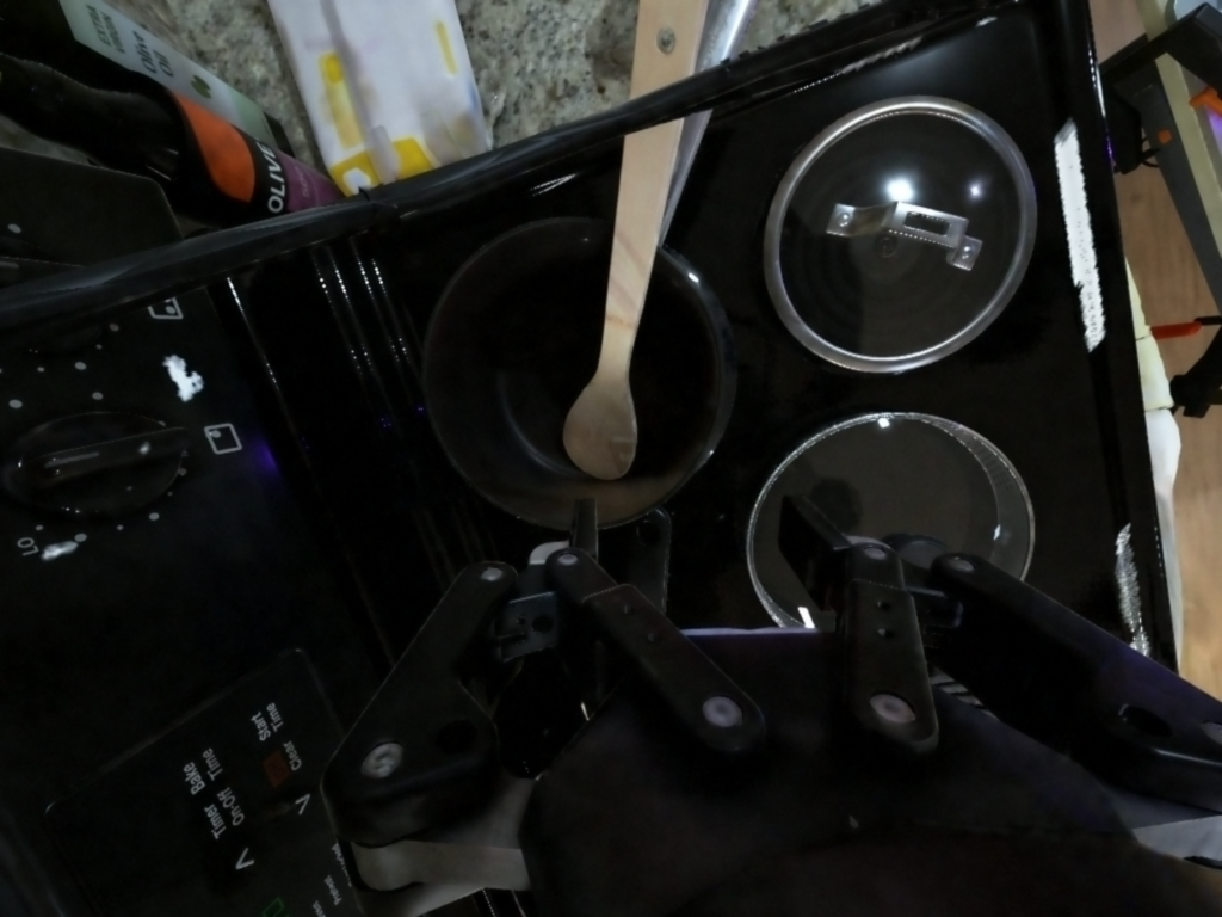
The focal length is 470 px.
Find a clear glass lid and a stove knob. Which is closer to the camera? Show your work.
Clear glass lid: pixel (900, 210), depth ≈ 28.4 cm
Stove knob: pixel (65, 474), depth ≈ 17.8 cm
Compare the depths: 17.8 < 28.4
Closer: stove knob
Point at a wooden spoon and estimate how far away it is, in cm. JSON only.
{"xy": [611, 418], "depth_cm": 33.4}
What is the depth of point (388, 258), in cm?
39.1
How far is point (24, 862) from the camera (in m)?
0.167
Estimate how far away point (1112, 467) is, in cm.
35.4
